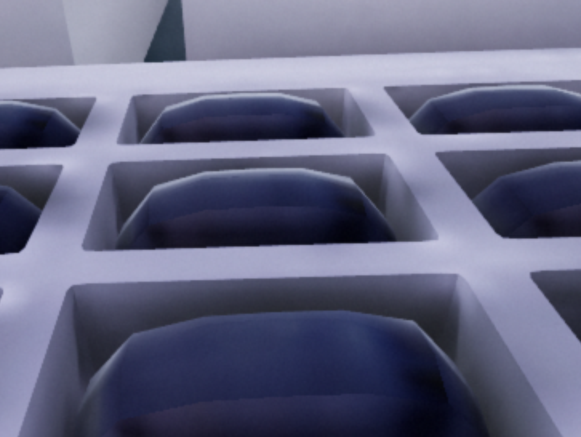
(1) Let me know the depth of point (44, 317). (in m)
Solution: 0.060 m
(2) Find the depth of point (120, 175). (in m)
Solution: 0.096 m
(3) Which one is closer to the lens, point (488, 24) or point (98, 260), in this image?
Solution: point (98, 260)
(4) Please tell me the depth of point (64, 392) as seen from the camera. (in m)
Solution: 0.061 m
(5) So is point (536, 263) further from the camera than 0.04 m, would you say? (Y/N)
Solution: Y
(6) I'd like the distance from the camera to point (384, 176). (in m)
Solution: 0.100 m
